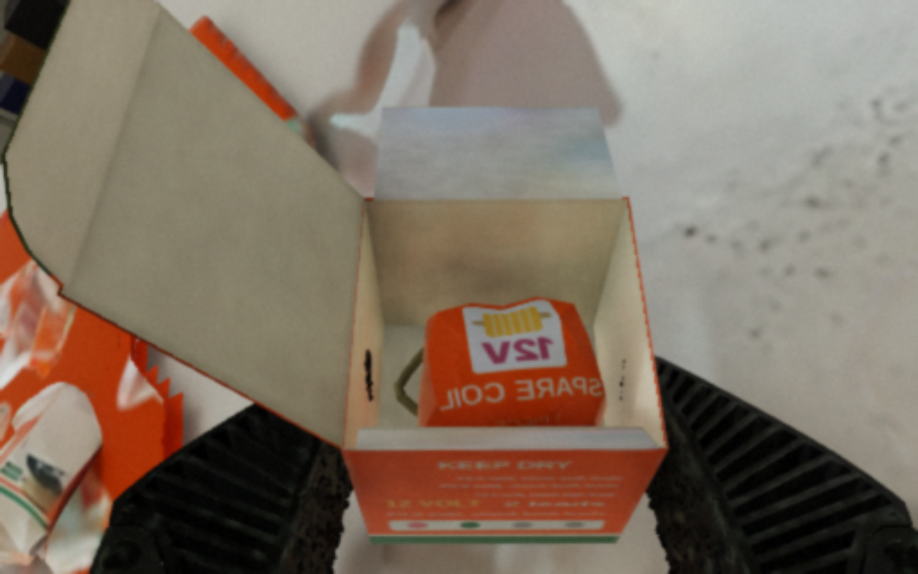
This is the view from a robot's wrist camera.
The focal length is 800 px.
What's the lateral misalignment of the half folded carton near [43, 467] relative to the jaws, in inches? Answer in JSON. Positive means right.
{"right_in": -8.0}
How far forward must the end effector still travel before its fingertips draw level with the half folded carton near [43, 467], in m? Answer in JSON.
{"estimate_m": 0.135}
